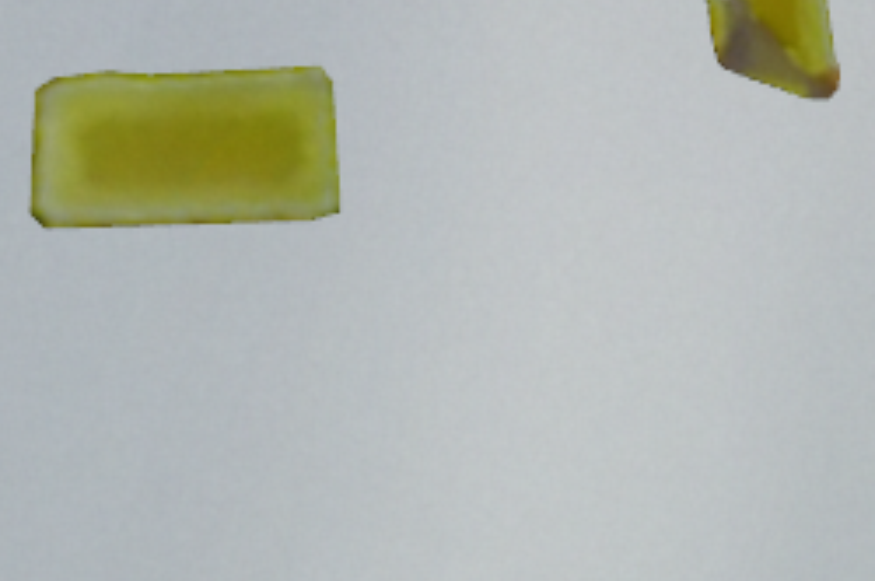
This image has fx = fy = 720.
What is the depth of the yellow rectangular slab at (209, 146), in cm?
8.8
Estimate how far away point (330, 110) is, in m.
0.101
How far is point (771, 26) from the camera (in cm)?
13.3
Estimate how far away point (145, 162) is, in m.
0.091
